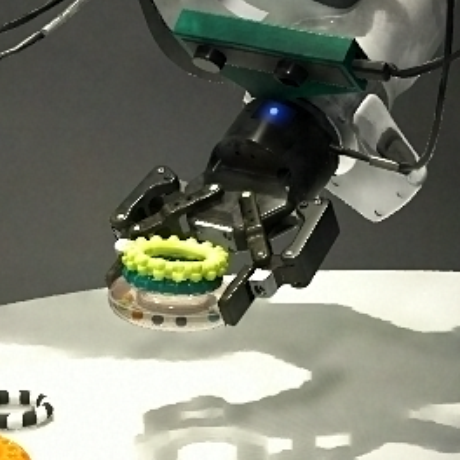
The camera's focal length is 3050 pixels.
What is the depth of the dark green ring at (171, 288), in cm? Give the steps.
Physical size ~ 6.1 cm
Edge pixels: (123, 277), (219, 287)
Size in pixels = sqrt((219 - 123)**2 + (287 - 277)**2) = 97 px
Depth = focal length * physical size / size in pixels = 3050 * 6.1 / 97 = 191.8 cm
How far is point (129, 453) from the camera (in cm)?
196.2
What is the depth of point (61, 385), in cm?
210.1
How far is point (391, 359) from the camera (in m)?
2.146
